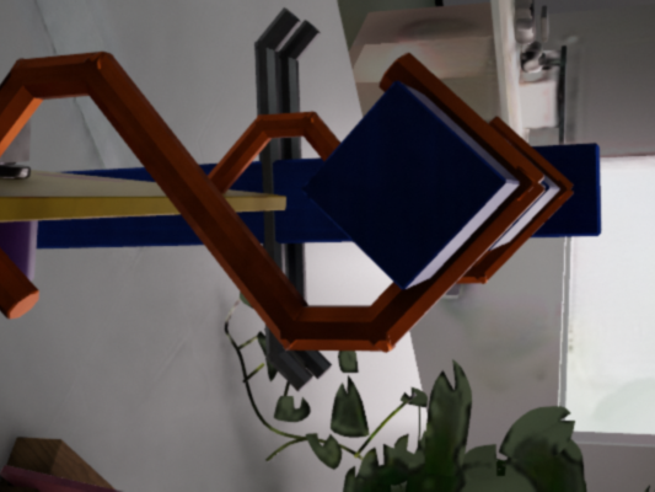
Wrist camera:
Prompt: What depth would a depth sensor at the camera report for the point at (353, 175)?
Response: 10.5 cm.

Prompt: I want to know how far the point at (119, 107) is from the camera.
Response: 13.2 cm.

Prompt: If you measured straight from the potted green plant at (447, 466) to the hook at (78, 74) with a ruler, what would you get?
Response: 66.7 cm.

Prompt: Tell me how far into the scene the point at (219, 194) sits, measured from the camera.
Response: 13.1 cm.

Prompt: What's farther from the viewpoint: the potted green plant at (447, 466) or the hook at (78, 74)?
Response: The potted green plant.

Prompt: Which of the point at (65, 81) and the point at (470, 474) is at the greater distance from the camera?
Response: The point at (470, 474).

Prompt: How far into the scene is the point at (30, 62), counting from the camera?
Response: 13.7 cm.

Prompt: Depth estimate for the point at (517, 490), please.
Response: 74.0 cm.

